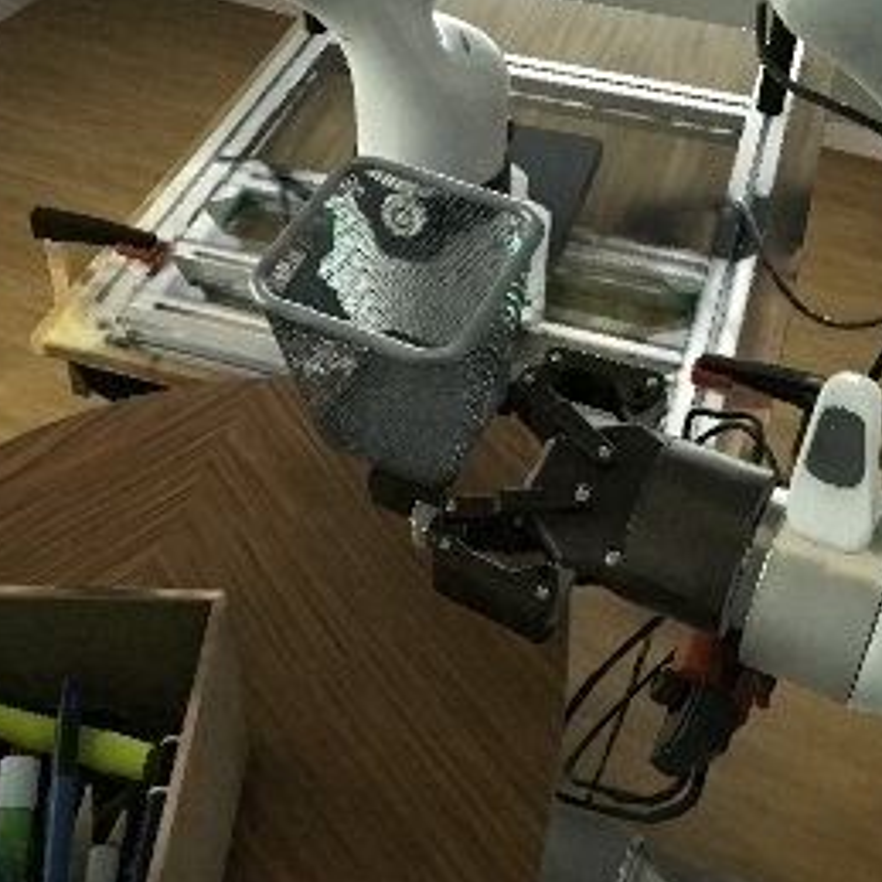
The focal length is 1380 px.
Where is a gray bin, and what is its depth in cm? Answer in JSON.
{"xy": [430, 362], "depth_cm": 52.3}
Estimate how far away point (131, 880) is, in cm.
51.8
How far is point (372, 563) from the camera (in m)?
0.710
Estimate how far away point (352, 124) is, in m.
1.429
